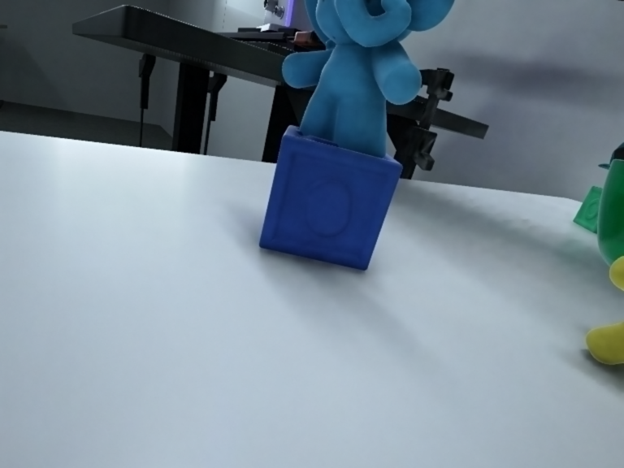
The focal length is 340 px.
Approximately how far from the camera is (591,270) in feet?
0.89

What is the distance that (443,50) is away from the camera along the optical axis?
1.12m

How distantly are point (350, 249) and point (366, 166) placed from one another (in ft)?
0.13

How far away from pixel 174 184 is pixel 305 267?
11.5 centimetres

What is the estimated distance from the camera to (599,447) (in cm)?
9.9

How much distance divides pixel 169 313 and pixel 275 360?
0.04 m

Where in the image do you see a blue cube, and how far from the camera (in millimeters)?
(338, 200), 153 millimeters

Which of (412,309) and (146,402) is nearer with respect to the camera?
(146,402)

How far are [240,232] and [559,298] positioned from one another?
0.609 ft

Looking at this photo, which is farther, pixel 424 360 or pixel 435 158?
pixel 435 158

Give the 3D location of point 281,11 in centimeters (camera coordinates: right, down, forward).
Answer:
(-4.9, -35.4, 54.7)

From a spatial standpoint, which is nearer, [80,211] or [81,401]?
[81,401]

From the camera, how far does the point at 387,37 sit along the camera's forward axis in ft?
0.42

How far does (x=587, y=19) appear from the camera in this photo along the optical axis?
80.9 centimetres

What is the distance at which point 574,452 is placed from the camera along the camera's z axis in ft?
0.31

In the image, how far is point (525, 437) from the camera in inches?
3.75

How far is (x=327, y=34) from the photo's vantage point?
0.15 metres

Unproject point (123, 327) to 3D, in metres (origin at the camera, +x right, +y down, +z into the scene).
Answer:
(-0.053, 0.026, 0.096)
